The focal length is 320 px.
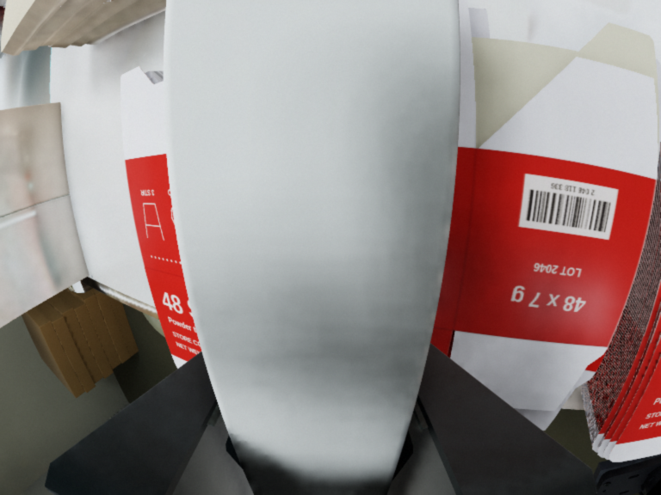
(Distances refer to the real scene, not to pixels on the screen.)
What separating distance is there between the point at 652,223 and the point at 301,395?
0.204 meters

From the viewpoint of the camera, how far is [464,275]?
0.133 meters

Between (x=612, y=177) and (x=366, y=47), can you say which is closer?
(x=366, y=47)

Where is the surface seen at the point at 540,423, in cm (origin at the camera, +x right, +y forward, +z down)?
(12.8, 14.3, 10.7)

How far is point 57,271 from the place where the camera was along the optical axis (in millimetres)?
381

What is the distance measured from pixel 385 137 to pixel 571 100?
12.0cm

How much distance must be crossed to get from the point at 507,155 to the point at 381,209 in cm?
10.8

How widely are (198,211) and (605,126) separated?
0.143 meters

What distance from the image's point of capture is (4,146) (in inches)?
10.42

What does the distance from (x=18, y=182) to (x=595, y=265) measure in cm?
61.5

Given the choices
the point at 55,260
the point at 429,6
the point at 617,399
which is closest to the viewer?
the point at 429,6

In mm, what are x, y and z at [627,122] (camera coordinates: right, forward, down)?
(121, 81, -51)

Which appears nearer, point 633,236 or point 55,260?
point 633,236

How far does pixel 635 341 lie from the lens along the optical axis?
0.123 meters

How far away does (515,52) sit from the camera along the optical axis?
0.094 meters

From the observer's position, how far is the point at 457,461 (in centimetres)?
3.3

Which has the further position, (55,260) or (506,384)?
(55,260)

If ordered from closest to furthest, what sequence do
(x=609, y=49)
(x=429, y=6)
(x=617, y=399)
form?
(x=429, y=6)
(x=609, y=49)
(x=617, y=399)

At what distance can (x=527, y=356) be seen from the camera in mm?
133

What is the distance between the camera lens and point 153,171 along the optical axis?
184 millimetres

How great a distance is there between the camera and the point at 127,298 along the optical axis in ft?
1.350

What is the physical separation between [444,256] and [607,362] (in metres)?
0.240

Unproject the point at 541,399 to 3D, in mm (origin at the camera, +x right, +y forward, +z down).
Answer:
(118, 136, 85)
